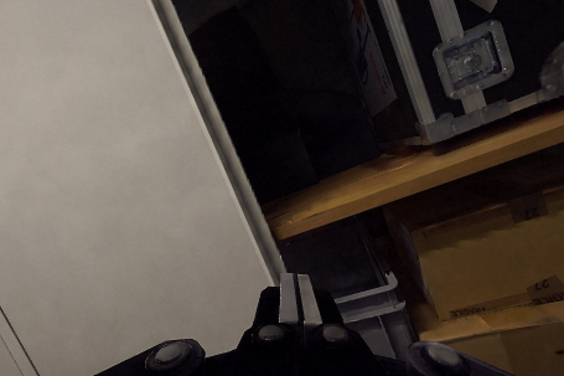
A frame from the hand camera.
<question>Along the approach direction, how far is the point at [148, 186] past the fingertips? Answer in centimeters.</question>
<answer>About 30.7 centimeters.</answer>
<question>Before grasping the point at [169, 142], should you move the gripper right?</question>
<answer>No.</answer>
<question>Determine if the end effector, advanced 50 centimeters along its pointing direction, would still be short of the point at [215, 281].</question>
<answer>No.</answer>
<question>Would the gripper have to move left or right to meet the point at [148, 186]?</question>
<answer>Left.</answer>
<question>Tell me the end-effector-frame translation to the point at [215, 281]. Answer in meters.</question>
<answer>0.125 meters left, 0.115 meters down and 0.314 meters forward.</answer>
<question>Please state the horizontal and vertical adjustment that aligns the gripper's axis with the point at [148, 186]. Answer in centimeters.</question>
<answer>23.6 centimeters left and 5.1 centimeters up.</answer>
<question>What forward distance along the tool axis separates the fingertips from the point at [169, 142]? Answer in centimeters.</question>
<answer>About 28.6 centimeters.</answer>
